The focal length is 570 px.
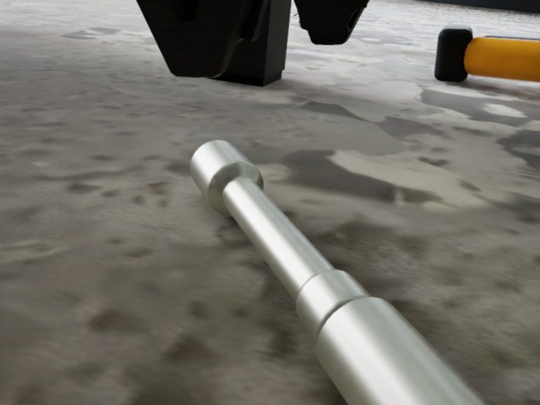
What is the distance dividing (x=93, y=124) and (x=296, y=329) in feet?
0.669

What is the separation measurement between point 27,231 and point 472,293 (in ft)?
0.465

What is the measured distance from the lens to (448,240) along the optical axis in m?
0.209

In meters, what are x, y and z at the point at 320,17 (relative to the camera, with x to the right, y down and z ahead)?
(0.016, -0.057, 0.176)

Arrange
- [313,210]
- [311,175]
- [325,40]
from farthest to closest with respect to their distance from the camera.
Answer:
[311,175]
[313,210]
[325,40]

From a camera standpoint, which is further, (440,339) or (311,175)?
(311,175)

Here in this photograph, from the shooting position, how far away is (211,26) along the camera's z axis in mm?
101

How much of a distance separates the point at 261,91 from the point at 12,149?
0.217 meters

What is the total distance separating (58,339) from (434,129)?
294mm

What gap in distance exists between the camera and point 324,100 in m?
0.421

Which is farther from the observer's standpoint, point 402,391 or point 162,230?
point 162,230

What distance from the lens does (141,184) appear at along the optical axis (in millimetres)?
231

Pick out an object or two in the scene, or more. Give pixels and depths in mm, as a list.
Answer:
- silver socket extension bar (384, 365): 106 mm

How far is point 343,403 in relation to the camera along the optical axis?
12.3 cm

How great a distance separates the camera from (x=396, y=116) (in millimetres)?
394

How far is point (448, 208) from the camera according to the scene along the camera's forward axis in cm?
23.9

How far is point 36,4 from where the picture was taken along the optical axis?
919mm

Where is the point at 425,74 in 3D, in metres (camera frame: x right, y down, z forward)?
(0.163, -0.135, 0.597)
